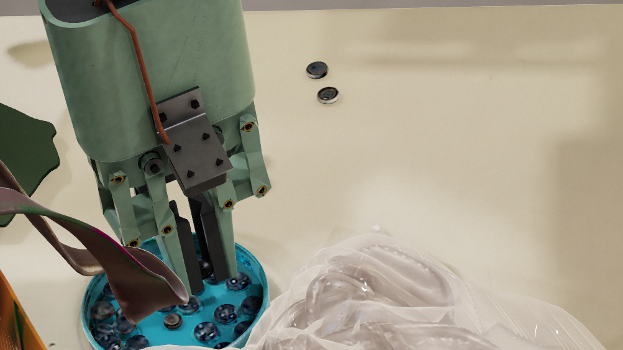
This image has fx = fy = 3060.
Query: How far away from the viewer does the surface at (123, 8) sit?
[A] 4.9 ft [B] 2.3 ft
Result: A
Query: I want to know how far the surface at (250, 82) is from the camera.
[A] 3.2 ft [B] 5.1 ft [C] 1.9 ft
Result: B
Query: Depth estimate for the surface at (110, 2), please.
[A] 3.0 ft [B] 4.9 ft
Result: B
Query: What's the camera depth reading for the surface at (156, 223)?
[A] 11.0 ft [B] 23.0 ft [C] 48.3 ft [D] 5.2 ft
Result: D
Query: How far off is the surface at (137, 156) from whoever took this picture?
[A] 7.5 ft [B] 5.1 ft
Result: B
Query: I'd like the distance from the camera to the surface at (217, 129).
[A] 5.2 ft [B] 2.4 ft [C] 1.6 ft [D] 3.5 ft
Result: A
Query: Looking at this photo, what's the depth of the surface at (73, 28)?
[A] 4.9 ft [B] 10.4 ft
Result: A
